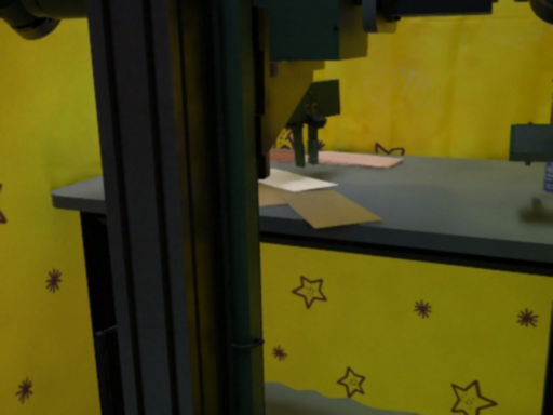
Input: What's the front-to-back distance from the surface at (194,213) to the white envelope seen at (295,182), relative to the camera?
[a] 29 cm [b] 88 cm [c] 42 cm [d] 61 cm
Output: [d]
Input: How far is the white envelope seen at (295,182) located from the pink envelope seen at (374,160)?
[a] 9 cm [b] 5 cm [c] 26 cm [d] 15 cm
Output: [c]
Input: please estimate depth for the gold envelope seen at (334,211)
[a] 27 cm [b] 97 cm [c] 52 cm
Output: [b]
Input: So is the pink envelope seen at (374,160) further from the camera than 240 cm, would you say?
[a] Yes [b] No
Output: [b]
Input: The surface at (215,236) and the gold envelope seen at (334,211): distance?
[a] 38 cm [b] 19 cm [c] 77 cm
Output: [a]
